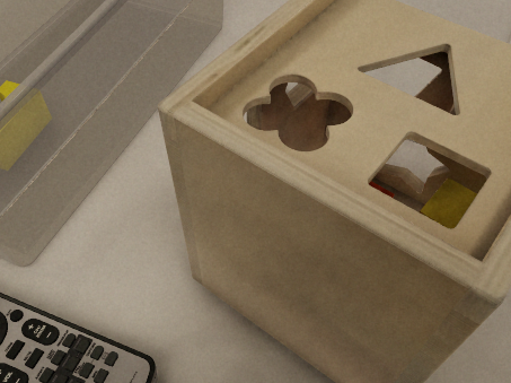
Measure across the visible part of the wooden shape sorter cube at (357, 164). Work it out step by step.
Physical size ≈ 18.3 cm
Edge pixels: (247, 318), (459, 24)
Size in the image = √((459 - 247)² + (318 - 24)²) = 362 px
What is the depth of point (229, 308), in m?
0.30
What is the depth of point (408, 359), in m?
0.20
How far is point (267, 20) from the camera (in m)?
0.22
